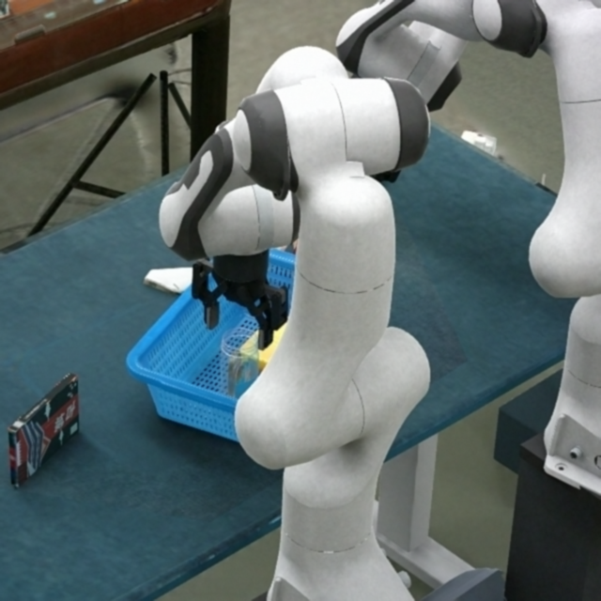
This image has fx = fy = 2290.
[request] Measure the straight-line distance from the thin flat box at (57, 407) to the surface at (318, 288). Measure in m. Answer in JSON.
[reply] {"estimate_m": 0.67}
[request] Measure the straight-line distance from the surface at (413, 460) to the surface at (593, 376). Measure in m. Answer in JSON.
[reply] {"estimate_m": 0.91}
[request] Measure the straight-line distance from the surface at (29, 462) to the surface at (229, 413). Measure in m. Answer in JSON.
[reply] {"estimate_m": 0.27}
